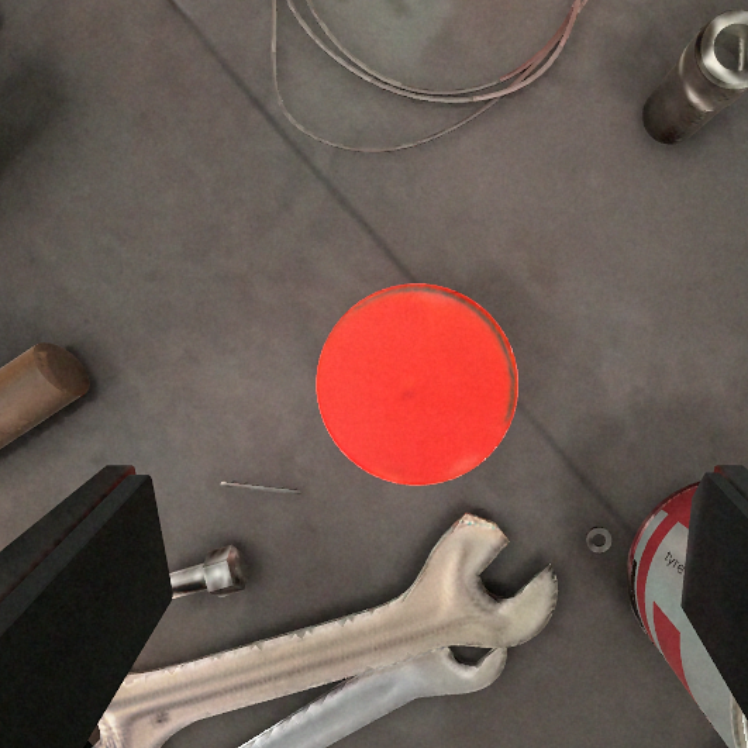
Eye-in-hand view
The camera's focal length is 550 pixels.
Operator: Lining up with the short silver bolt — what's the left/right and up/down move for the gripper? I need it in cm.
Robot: left: 7.4 centimeters, then down: 7.8 centimeters
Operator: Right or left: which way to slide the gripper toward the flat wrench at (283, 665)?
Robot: left
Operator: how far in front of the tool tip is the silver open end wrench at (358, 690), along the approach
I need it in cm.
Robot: 8.0 centimeters
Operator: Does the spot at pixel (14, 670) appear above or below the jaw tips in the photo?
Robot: below
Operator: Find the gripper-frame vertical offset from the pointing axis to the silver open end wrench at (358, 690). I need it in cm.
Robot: down: 12.4 centimeters
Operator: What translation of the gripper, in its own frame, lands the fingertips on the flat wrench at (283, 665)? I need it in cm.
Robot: left: 5.1 centimeters, then down: 11.3 centimeters, then forward: 8.1 centimeters
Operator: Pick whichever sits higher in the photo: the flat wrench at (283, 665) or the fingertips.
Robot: the fingertips
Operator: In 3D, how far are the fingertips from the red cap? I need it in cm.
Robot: 7.1 centimeters
